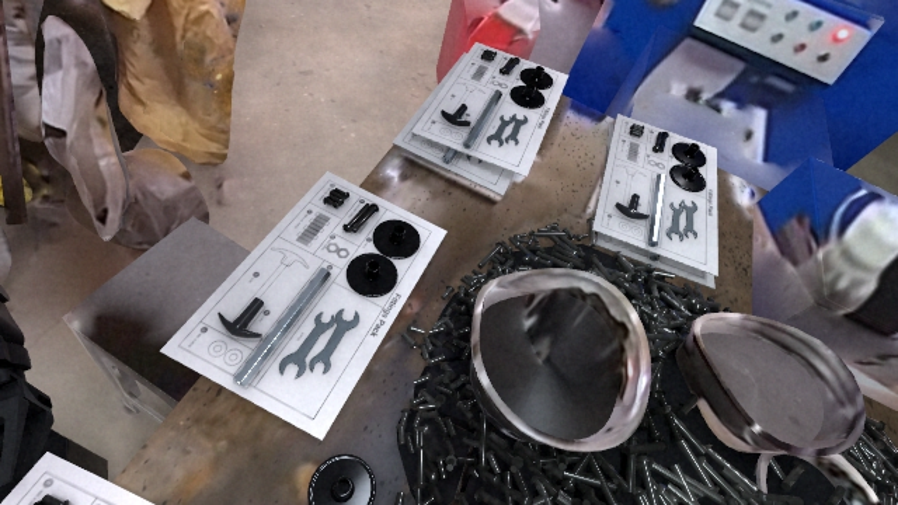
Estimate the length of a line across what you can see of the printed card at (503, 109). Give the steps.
Physical size ≈ 22.4 cm
Edges: (444, 86), (547, 126)
Apparent size = sqrt((547 - 444)^2 + (126 - 86)^2) = 110 px
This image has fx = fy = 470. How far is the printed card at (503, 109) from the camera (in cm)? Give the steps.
Distance = focal length * physical size / apparent size = 470 * 22.4 / 110 = 95.7 cm
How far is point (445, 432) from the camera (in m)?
0.57
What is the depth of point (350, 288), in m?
0.68
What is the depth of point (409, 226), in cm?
75.7
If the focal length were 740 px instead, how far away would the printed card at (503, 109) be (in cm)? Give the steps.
Distance = focal length * physical size / apparent size = 740 * 22.4 / 110 = 150.7 cm
